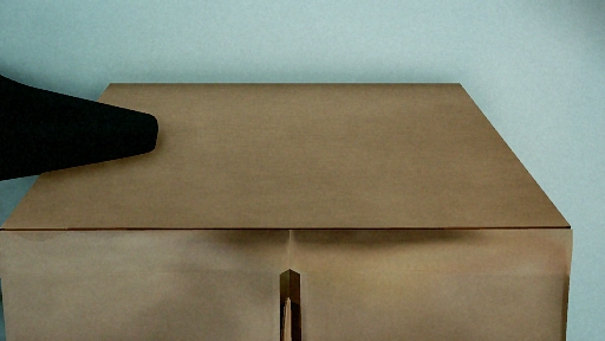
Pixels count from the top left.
Q1. What's the camera depth reading for point (320, 193)?
A1. 13.1cm

Q2. is point (293, 177) further away than 9cm from cam
Answer yes or no.
A2. yes

Q3. Quick check: how far is point (293, 177) from point (466, 114)?
A3. 5.6cm

Q4. Estimate the extra distance from the camera to point (428, 110) compared with point (398, 295).
A4. 6.3cm

Q5. How far is point (392, 96) from me, looking through this camera?
A5. 18.4cm

Q6. Point (466, 114) is how far from the camera?
A6. 17.2cm

